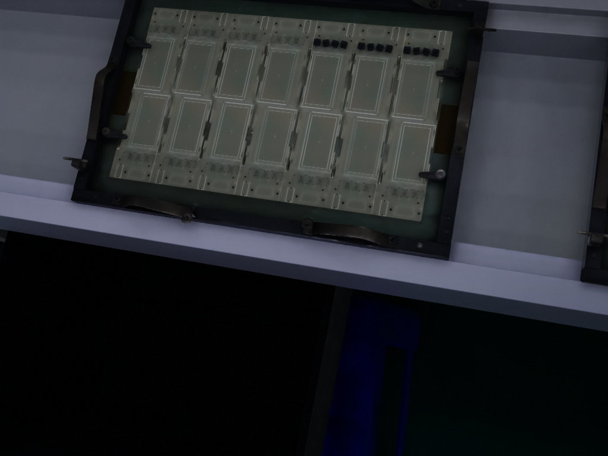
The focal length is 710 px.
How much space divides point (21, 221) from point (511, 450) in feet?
3.038

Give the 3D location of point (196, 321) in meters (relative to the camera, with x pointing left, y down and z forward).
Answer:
(0.142, 0.124, 0.933)

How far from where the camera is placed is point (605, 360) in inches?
49.09

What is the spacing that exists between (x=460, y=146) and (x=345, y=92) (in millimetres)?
124

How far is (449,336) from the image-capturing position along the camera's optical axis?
1.308 m

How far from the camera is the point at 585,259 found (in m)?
0.583

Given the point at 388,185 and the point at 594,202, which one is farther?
the point at 388,185

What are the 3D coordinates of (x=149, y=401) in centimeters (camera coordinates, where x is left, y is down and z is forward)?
(20.1, 22.5, 91.9)

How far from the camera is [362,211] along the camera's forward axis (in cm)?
63.8

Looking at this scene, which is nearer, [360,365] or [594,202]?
[594,202]

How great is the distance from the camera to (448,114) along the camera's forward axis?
0.646m

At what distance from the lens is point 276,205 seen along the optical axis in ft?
2.154

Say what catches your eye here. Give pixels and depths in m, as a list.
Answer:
- circuit board panel [268,164]: 0.666 m
- solder pallet [133,34]: 0.733 m

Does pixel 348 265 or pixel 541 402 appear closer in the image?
pixel 348 265

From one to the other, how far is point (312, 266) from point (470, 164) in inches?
7.42

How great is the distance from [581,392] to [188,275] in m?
0.742

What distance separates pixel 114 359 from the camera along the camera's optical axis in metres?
0.942

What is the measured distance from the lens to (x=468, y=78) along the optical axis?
2.075 ft
